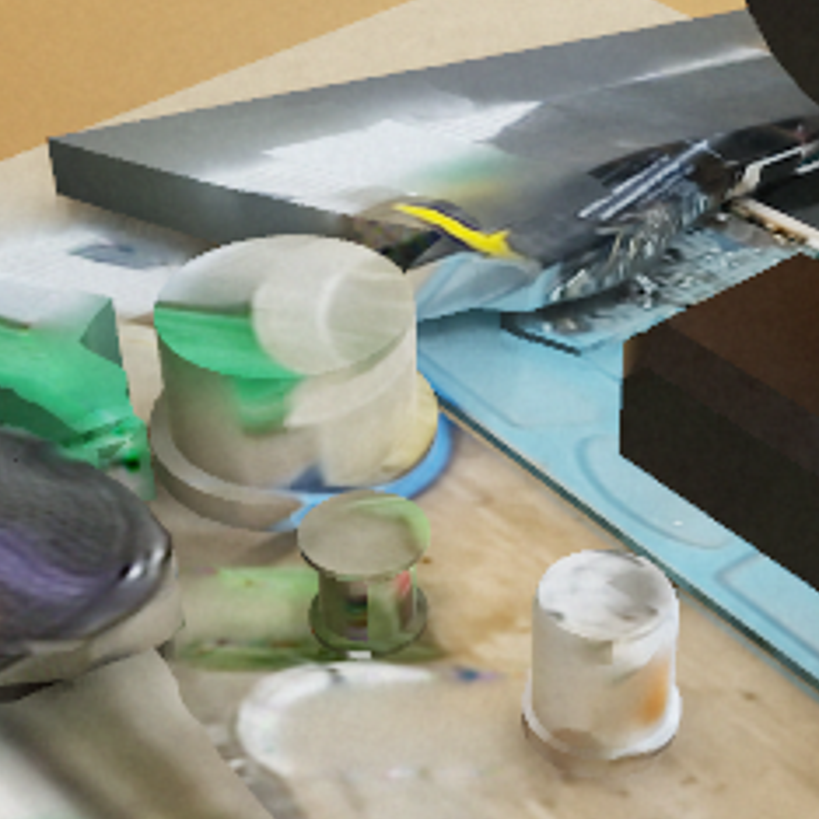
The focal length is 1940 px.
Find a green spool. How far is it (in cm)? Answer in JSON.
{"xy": [348, 544], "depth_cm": 46.5}
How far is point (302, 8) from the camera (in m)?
1.096
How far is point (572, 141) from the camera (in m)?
0.618
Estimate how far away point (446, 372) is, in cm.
56.3
